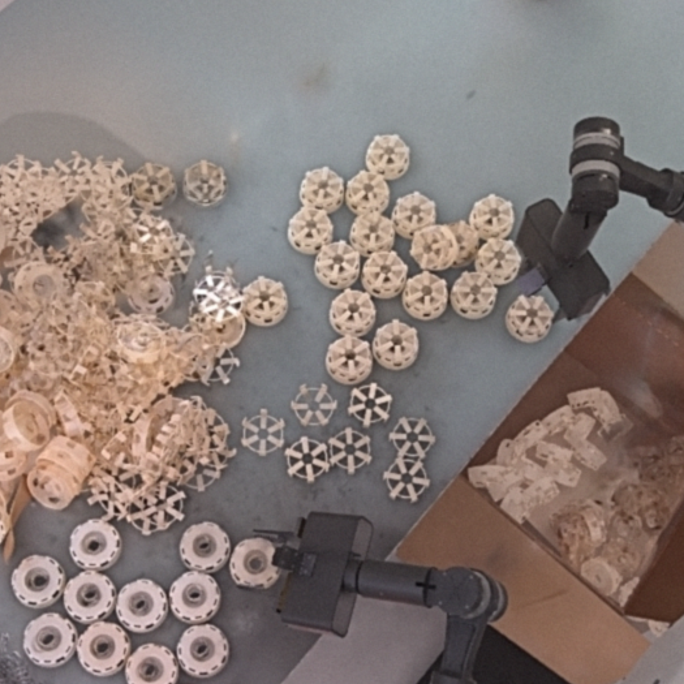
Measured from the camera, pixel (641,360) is 231 cm away.
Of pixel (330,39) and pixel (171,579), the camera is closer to pixel (171,579).
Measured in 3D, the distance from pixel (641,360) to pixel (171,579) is 109 cm.
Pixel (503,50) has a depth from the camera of 198 cm.
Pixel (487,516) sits 206 cm from the camera.
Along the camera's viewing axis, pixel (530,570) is 203 cm out.
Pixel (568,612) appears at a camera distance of 201 cm.
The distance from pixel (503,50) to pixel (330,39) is 28 cm.
